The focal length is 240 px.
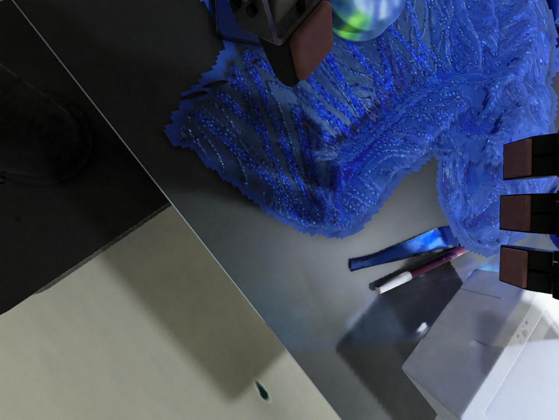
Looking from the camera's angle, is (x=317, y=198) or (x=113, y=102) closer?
(x=113, y=102)

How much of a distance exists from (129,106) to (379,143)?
0.253 metres

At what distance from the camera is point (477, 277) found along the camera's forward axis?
11.88 inches

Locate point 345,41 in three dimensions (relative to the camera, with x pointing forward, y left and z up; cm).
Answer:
(27.1, -7.5, 19.2)

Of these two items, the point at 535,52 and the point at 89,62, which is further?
the point at 535,52

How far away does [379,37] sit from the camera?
0.286 meters

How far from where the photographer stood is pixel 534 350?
24.8 cm

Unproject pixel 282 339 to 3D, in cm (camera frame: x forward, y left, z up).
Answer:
(25.6, -0.3, -14.0)

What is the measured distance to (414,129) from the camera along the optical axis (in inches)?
10.90

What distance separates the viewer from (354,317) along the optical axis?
28.5 cm

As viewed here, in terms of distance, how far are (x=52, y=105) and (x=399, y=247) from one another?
2.101 feet

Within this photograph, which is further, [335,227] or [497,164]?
[497,164]

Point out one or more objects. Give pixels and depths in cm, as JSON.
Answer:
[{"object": "glossy blue strip", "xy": [438, 242], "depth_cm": 32.5}]

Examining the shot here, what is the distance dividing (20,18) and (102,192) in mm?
397

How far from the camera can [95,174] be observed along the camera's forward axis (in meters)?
0.546

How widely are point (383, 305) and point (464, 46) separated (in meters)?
0.351

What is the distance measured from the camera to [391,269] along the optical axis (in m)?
0.302

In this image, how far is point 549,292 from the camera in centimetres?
14.8
